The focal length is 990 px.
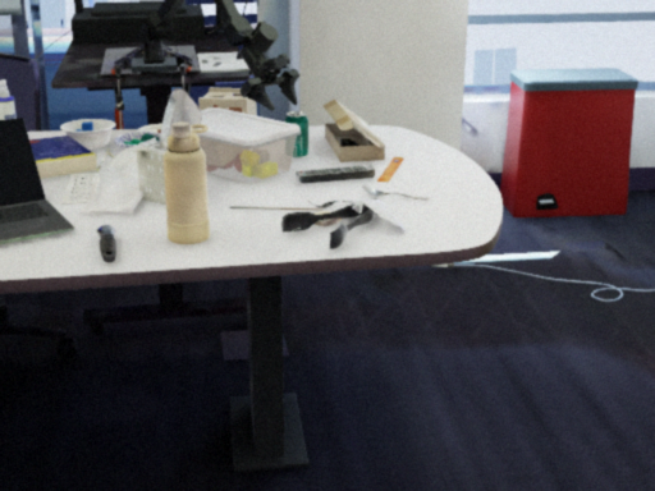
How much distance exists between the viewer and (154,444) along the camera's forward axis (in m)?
2.757

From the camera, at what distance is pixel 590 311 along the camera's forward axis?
356.8cm

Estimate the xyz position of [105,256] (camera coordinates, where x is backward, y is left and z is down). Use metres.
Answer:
(-2.017, 0.454, 0.022)

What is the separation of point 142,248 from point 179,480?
786 mm

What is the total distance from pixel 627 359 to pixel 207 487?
4.827 ft

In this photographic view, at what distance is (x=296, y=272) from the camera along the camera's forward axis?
2.047 meters

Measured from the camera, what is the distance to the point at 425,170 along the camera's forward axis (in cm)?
263.1

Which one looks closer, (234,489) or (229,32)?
(234,489)

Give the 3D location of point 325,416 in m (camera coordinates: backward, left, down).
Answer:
(-2.896, 0.006, 0.502)

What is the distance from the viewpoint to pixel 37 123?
10.478ft

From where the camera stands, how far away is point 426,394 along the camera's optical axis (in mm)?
3014

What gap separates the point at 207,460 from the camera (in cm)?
268.1

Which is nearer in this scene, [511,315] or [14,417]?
[14,417]

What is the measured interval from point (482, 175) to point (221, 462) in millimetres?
1042

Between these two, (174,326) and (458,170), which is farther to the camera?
(174,326)

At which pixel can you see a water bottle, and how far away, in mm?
(181,224), 2109 mm

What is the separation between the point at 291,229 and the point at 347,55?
2.038 metres

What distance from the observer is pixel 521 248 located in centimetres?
414.1

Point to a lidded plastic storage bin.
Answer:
(262,165)

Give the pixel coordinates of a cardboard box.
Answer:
[361, 131]

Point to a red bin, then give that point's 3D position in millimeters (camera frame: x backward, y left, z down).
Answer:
(537, 174), at (-4437, -947, -320)
